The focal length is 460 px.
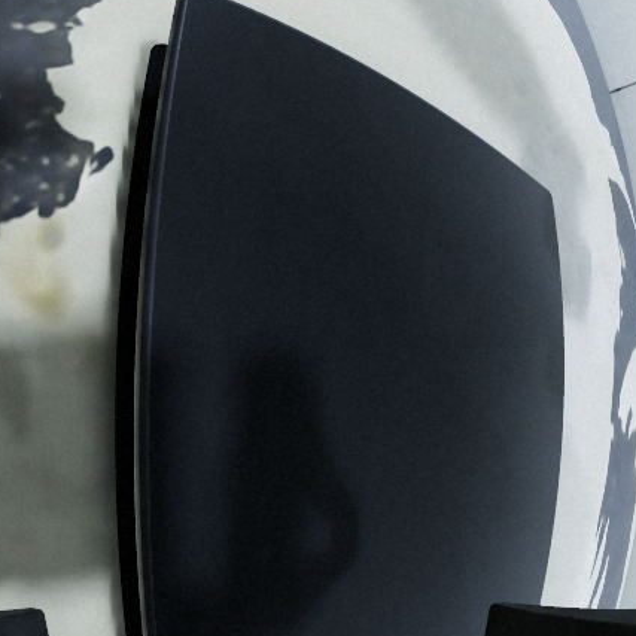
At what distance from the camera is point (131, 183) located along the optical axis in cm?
11.0

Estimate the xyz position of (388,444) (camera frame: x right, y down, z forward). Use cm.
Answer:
(2.0, 3.4, 12.2)

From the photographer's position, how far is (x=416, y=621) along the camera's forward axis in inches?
5.05

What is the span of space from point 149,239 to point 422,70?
0.182 meters

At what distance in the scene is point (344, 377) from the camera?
11.4 cm

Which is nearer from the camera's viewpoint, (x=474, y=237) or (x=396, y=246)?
(x=396, y=246)

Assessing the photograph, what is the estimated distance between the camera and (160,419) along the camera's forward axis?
0.083 m

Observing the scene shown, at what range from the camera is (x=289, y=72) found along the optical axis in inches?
4.39

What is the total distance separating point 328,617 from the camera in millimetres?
105

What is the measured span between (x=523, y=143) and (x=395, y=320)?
198 mm

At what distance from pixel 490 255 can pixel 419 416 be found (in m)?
0.074

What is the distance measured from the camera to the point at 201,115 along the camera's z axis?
0.307 ft

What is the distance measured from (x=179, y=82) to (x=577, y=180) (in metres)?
0.311

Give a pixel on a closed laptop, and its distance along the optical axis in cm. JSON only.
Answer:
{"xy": [303, 245], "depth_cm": 10.9}

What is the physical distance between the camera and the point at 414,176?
0.462 feet

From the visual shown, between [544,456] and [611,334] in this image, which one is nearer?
[544,456]

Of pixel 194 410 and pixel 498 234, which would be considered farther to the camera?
pixel 498 234

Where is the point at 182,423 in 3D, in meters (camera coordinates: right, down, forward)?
(-0.026, 0.021, 0.085)
